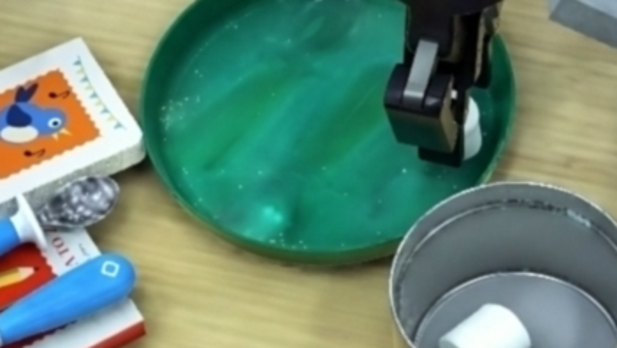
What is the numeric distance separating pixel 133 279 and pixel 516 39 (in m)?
0.243

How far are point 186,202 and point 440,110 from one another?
15.8 centimetres

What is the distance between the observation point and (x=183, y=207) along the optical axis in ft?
5.052

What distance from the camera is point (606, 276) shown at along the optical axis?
146.0 centimetres

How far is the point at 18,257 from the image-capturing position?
60.19 inches

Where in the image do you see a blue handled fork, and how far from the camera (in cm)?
(38,308), 149.0 cm

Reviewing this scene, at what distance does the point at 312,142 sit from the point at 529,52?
122 millimetres

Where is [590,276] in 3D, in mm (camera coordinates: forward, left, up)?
(1473, -130, -47)

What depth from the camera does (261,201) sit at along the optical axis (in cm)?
155.2

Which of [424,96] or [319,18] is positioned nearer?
[424,96]

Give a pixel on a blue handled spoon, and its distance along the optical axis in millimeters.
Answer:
(67, 210), 1535 millimeters

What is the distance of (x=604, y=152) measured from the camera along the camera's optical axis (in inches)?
61.39

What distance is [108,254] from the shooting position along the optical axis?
1.506 m

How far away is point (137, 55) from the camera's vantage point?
1.614 meters

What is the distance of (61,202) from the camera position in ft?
5.039

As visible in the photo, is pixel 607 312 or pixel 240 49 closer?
pixel 607 312

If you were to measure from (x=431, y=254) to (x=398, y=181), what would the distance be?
0.332 feet

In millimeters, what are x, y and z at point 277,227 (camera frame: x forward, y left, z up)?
(1542, 15, -26)
